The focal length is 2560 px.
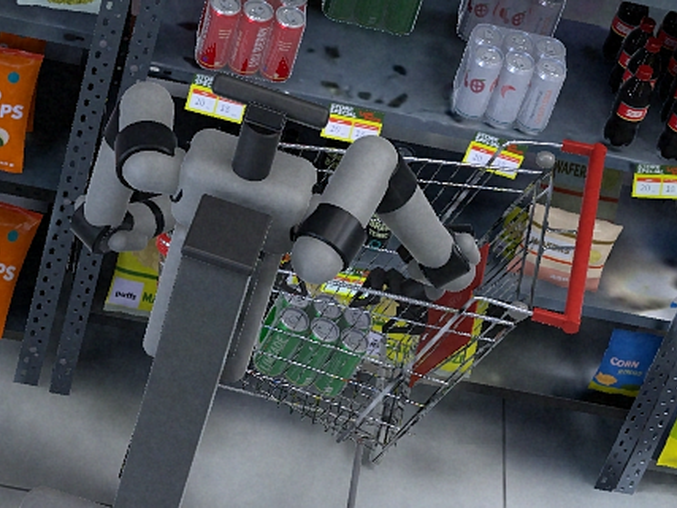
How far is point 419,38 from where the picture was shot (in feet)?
15.643

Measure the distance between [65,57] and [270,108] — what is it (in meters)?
1.389

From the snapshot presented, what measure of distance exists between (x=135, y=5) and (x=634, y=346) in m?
1.224

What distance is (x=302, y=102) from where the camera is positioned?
3.747 metres

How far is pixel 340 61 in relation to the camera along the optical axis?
4665 mm

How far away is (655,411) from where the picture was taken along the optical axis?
512.7cm

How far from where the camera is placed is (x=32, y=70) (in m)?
4.693

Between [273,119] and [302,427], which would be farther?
[302,427]

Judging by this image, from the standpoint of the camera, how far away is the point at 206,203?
12.432 ft

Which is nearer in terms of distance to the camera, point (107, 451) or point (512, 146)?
point (512, 146)

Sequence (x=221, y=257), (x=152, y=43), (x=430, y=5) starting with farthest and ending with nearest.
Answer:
(x=430, y=5)
(x=152, y=43)
(x=221, y=257)

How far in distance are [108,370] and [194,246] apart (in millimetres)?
1522

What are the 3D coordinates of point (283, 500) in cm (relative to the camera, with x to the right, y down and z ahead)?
(-11.0, 48.7, 506.2)

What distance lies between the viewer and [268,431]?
5.185m

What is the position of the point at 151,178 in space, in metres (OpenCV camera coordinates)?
(-0.280, -0.113, 3.835)

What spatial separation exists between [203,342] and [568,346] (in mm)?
1557

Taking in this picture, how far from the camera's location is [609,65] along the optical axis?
4.848 m
